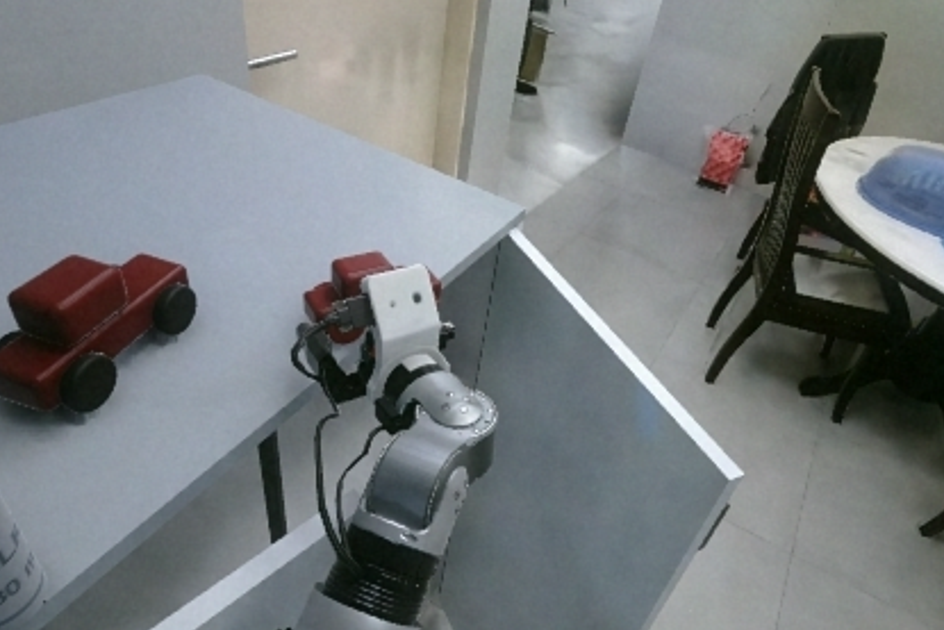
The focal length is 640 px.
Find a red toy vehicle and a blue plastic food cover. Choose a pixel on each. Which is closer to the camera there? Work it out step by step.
Red toy vehicle: pixel (98, 317), depth ≈ 47.8 cm
Blue plastic food cover: pixel (931, 201), depth ≈ 179.4 cm
Depths: 47.8 < 179.4
Answer: red toy vehicle
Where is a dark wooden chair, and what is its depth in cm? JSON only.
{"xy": [840, 310], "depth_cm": 200.6}
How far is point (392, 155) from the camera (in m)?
0.904
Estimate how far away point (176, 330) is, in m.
0.554
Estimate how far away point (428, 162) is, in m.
1.992
